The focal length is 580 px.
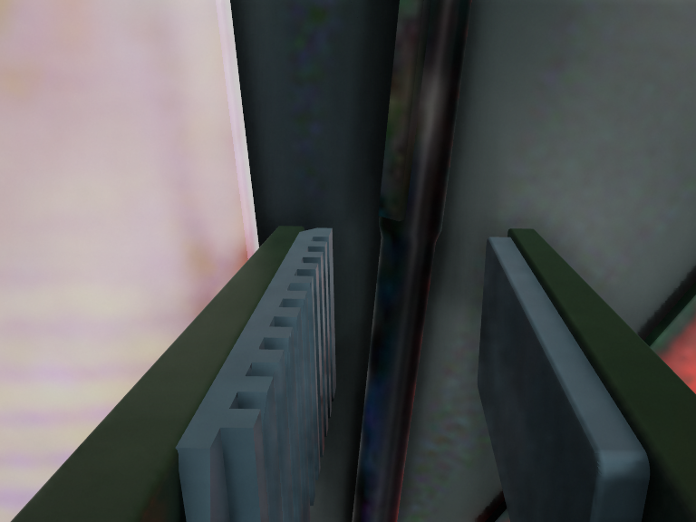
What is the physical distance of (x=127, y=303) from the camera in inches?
3.51

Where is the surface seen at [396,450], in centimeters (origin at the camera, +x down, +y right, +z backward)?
(3.1, 0.8, -9.4)

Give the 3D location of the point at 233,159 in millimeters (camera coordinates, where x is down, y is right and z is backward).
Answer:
(-14, -16, -80)

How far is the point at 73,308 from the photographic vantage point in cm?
9.0

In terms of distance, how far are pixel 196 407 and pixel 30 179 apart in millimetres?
61

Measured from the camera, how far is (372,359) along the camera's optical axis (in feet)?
0.296

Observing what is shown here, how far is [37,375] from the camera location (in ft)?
0.311

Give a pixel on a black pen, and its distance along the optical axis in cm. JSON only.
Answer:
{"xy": [401, 323], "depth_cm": 8.6}

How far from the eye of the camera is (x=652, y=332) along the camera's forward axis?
91 millimetres

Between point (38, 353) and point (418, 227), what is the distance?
62 mm

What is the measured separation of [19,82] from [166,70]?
0.020 metres

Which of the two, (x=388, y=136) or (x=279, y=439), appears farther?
(x=388, y=136)

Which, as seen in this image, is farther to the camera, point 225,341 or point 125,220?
point 125,220

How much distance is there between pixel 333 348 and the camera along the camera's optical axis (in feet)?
0.266

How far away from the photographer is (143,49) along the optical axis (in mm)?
77

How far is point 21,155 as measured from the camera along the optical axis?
83 mm

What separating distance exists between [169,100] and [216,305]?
3.8 cm

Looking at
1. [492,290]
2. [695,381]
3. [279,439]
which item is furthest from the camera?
[695,381]
